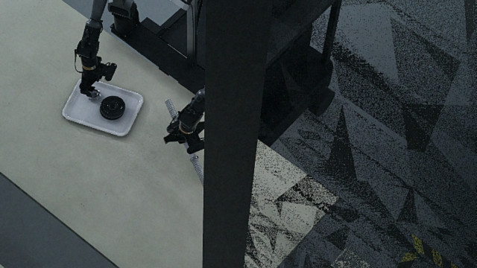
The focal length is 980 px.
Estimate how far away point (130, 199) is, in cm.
348.7
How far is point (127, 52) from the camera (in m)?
3.816
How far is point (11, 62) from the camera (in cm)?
377.1
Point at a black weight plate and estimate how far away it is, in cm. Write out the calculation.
Position in the image: (119, 106)
Edges: (99, 106), (125, 106)
Size in the image = 125 − 99 = 26 px
Physical size ≈ 9.3 cm
Depth = focal length × physical size ÷ size in the image = 980 × 9.3 ÷ 26 = 350.5 cm
